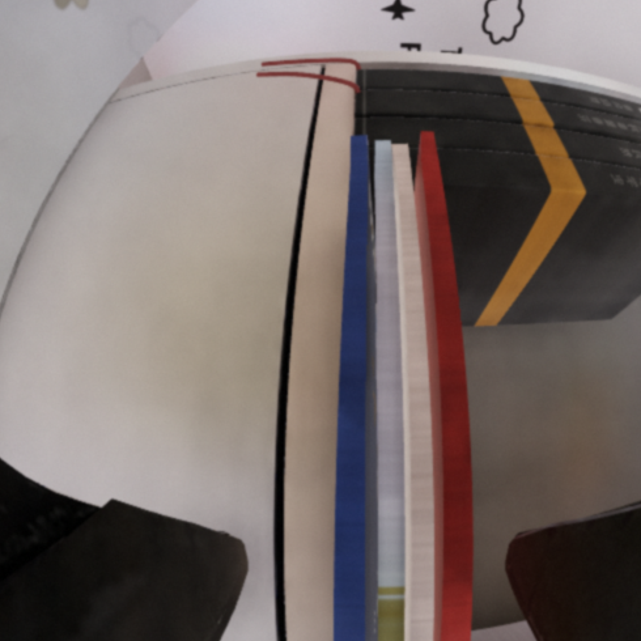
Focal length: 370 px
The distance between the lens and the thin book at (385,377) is 74 millimeters.
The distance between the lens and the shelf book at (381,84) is 169 millimeters.
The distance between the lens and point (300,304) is 129 millimeters.
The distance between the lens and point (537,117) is 149 millimeters.
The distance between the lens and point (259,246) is 140 millimeters.
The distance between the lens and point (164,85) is 209 millimeters.
